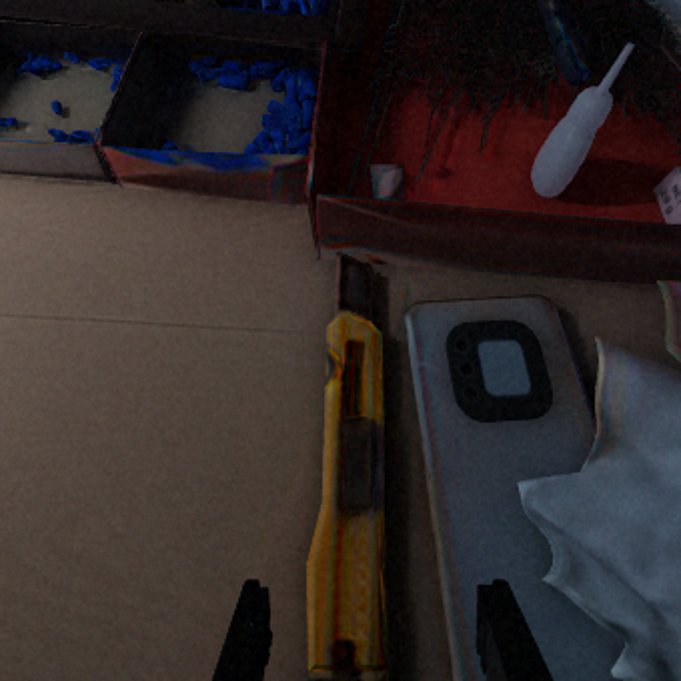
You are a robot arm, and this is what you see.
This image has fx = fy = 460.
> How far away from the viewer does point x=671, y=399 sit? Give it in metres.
0.220 metres
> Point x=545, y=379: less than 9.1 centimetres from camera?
nope
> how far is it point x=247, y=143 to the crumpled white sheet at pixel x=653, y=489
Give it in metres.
0.265 metres
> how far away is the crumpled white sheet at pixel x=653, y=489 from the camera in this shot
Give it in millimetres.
198 millimetres
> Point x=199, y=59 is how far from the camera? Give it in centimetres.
27.6 centimetres
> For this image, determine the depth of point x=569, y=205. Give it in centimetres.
26.2 centimetres
